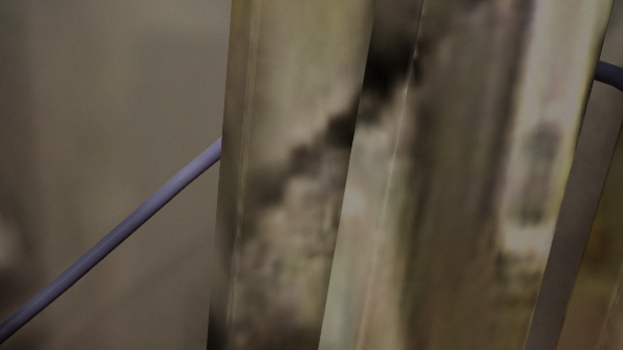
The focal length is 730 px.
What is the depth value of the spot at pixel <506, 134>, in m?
0.162 m.

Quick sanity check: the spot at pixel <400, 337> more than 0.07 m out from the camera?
Yep.

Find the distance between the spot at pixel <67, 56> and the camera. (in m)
0.269 m.

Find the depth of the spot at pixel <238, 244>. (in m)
0.171 m.

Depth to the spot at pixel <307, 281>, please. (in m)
0.184 m.

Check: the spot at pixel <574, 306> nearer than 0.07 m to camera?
Nope.

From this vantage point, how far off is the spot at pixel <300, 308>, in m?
0.186 m.

